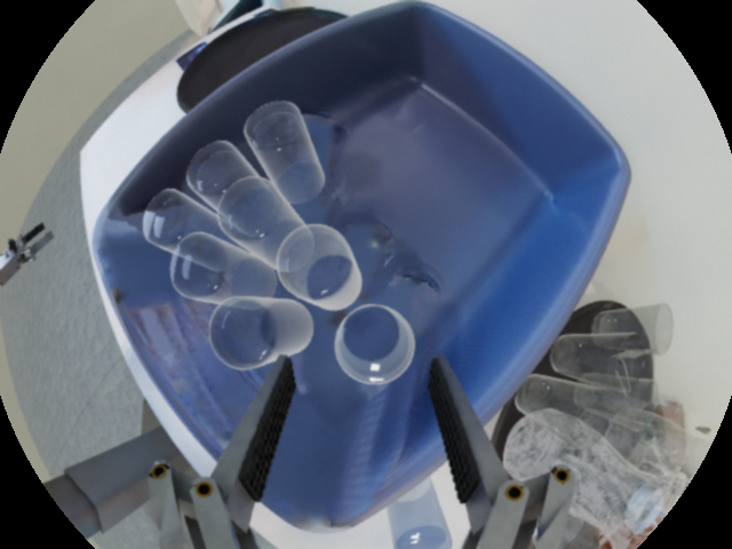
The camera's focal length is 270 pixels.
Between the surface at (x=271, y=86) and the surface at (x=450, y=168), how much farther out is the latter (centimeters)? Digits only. 9.9
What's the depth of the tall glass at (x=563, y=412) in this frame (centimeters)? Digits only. 17.5
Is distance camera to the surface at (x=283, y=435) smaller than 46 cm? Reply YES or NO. YES
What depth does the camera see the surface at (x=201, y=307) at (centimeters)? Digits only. 24.7
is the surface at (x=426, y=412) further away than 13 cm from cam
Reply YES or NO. YES
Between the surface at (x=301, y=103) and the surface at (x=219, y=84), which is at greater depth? surface at (x=219, y=84)
